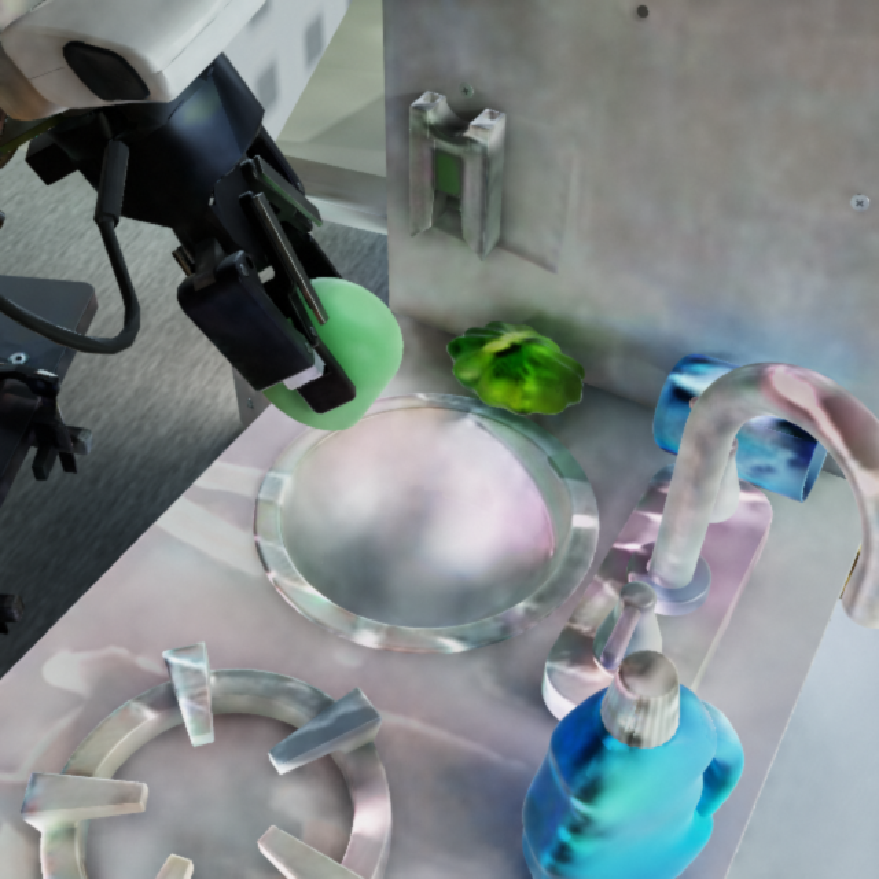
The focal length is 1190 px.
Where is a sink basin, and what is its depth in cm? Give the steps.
Location: (387, 562)
Endpoints: (252, 523), (598, 523)
Apparent size = 598 − 252 = 346 px
Actual size ≈ 16.7 cm
Distance = focal length × actual size / apparent size = 1190 × 16.7 / 346 = 57.4 cm
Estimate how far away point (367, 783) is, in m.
0.464
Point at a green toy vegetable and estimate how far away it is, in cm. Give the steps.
Location: (492, 368)
Endpoints: (466, 331), (564, 408)
Apparent size = √((564 − 466)² + (408 − 331)²) = 125 px
Actual size ≈ 6.9 cm
Distance = focal length × actual size / apparent size = 1190 × 6.9 / 125 = 65.7 cm
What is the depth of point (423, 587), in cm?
62.6
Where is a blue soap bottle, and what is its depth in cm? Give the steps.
Location: (621, 816)
Endpoints: (531, 781), (738, 781)
Apparent size = 738 − 531 = 207 px
Actual size ≈ 7.3 cm
Distance = focal length × actual size / apparent size = 1190 × 7.3 / 207 = 42.0 cm
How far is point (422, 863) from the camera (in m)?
0.453
